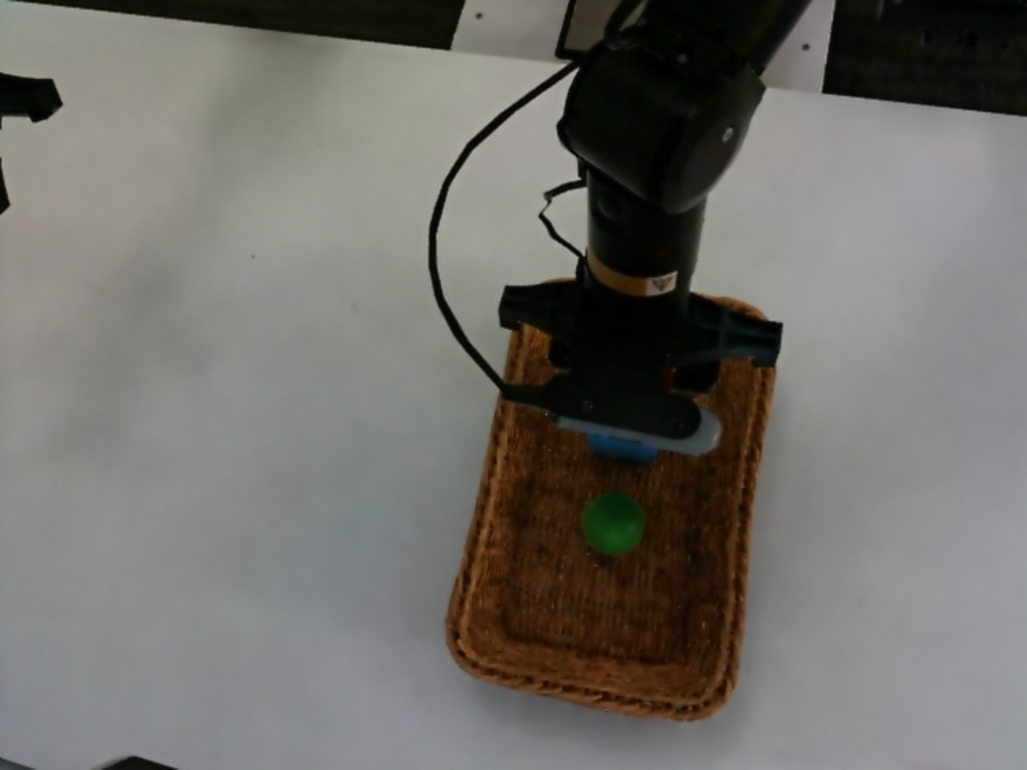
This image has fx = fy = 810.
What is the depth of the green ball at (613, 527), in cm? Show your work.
Real size ~ 4.3 cm
Opposite edges: (613, 492), (613, 554)
Apparent size = 554 - 492 = 62 px
Distance = focal length * real size / apparent size = 810 * 4.3 / 62 = 56.2 cm
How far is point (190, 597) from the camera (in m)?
0.65
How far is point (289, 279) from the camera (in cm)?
73.1
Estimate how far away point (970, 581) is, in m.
0.58
